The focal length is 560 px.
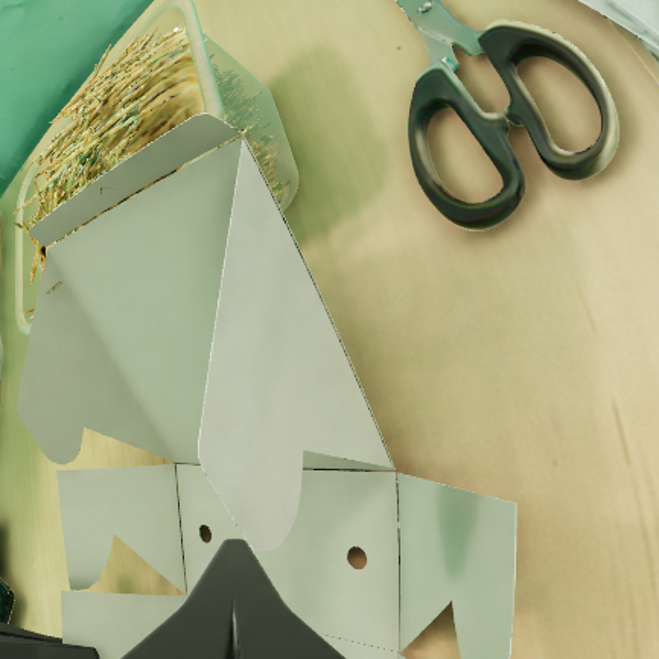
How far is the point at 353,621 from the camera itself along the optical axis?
0.195 m

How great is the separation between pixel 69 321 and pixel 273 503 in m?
0.145

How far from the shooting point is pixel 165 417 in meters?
0.244

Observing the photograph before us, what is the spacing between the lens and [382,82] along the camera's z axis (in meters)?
0.238

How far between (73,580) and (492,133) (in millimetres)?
290

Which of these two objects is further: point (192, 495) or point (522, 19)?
point (192, 495)

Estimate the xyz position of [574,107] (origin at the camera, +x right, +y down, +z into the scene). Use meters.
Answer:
(0.092, -0.082, 0.183)

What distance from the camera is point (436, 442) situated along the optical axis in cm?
19.6

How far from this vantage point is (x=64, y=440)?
254mm

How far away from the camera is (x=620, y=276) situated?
166mm

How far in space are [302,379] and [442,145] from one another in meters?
0.119

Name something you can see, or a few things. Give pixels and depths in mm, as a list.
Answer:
- black handled scissors (501, 37): 193 mm
- pale grey cardboard box (201, 327): 200 mm

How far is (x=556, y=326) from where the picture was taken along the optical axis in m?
0.177

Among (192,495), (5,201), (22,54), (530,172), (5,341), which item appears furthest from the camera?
(5,201)

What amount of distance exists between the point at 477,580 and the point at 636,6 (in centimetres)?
19.5

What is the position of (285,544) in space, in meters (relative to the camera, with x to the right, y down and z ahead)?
(-0.017, 0.088, 0.218)

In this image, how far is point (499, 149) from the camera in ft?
0.619

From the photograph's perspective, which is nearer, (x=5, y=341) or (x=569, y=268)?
(x=569, y=268)
